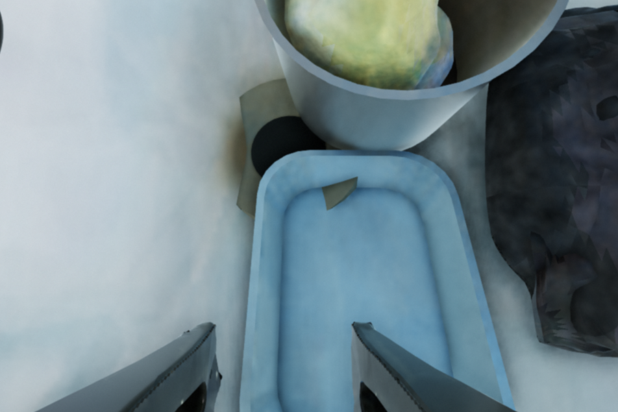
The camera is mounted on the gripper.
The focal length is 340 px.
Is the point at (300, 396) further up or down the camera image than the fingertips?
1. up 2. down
2.
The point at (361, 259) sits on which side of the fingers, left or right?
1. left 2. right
2.
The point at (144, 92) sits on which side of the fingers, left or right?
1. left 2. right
1.
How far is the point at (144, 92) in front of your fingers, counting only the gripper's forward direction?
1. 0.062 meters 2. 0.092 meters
1.
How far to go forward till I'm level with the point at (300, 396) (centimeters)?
2.0 centimeters
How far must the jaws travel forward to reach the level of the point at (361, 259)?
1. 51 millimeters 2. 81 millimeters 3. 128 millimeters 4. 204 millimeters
1.
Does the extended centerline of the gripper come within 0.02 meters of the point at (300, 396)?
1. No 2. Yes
1.
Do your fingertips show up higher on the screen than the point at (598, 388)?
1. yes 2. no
1.
